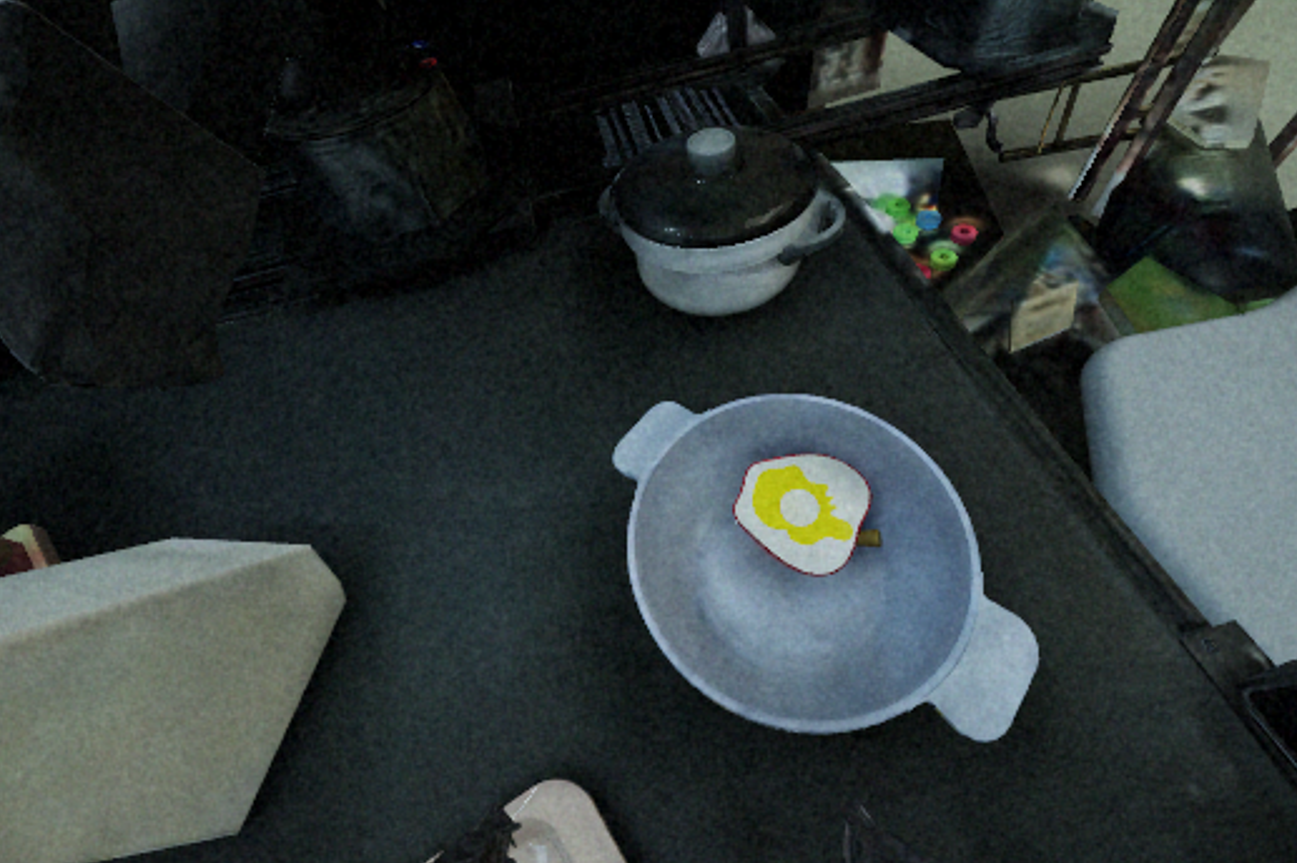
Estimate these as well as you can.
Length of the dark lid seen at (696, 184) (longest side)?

approx. 11.8 centimetres

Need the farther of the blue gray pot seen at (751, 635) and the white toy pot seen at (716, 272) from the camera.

the white toy pot

